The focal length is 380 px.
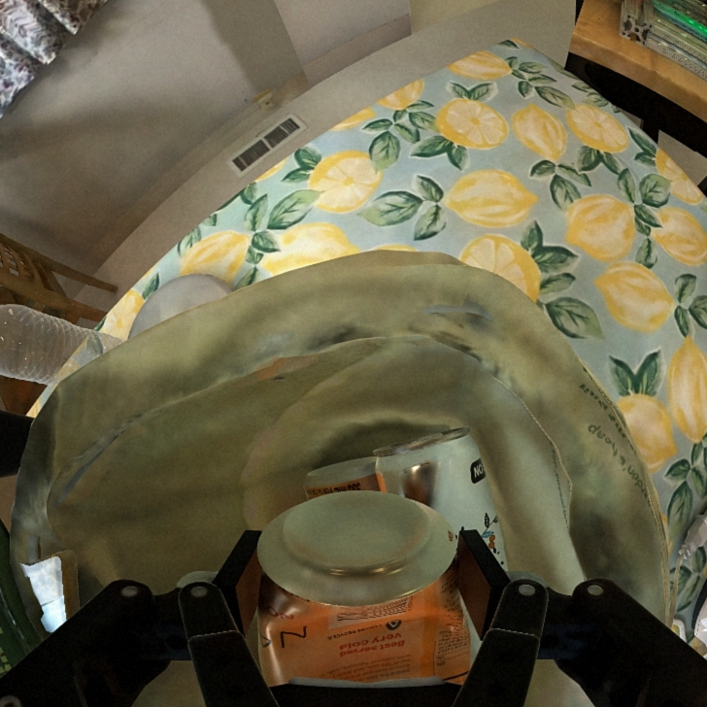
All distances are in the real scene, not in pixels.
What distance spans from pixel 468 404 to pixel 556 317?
0.557 feet

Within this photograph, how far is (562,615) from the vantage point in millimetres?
68

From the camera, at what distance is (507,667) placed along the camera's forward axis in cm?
4.7

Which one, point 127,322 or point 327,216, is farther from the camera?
point 127,322

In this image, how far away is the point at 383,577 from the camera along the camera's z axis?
0.288ft

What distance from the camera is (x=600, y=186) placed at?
0.297 meters

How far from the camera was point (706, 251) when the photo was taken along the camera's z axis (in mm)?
261

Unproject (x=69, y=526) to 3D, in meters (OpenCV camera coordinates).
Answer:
(-0.092, 0.055, 0.088)

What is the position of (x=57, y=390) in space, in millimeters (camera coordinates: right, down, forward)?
(-83, 10, 82)

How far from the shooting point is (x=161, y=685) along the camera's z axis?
0.267 feet

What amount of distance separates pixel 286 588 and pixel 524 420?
96 millimetres

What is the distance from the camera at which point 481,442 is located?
0.190 meters

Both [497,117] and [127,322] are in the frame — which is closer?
[497,117]

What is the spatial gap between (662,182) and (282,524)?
1.533 ft

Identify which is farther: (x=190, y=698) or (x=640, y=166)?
(x=640, y=166)

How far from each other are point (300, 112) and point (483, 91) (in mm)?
1268

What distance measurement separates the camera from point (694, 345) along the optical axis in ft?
0.825
